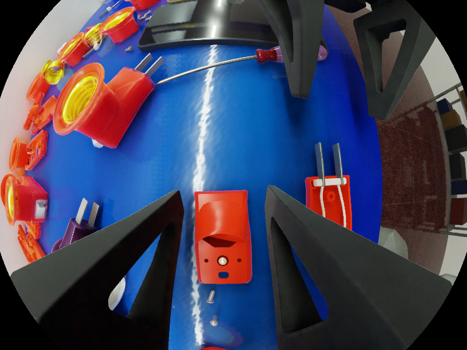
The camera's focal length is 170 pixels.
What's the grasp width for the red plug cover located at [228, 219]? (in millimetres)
29
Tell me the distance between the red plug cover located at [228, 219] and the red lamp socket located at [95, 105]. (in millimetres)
89
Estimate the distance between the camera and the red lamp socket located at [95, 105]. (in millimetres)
60
